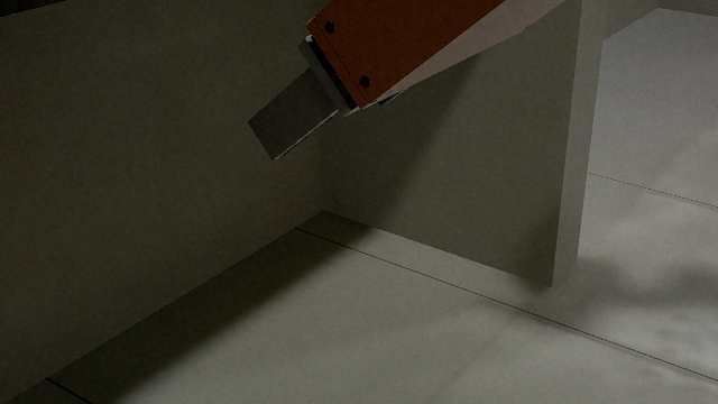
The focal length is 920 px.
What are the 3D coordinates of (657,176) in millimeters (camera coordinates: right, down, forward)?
(690, -58, 2118)

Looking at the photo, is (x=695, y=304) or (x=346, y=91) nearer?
(x=346, y=91)

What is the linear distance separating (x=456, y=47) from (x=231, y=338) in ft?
4.065

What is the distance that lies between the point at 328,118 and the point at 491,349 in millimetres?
1150

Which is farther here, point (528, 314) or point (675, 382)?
point (528, 314)

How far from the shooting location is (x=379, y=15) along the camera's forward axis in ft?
1.191

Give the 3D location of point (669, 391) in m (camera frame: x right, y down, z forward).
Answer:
(0.482, 0.294, 1.425)

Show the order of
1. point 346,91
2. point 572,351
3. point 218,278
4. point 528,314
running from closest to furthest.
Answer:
point 346,91 < point 572,351 < point 528,314 < point 218,278

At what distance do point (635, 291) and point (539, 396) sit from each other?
1.240 feet

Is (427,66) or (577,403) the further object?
(577,403)

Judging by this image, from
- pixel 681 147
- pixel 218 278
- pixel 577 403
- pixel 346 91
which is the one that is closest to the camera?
pixel 346 91

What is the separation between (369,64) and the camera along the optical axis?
0.374m

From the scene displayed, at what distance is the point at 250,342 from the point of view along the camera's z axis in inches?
60.76

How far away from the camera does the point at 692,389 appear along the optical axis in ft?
4.683

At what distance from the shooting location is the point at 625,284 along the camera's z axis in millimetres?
1703

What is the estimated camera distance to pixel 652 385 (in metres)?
1.438

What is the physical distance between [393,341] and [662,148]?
3.482ft

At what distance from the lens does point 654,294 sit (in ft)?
5.484

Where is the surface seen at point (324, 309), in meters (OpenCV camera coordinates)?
(-0.061, 0.191, 1.633)

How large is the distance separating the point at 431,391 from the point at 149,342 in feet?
1.583

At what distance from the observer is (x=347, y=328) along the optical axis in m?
1.580

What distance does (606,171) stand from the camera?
2147 mm

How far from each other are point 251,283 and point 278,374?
0.929ft
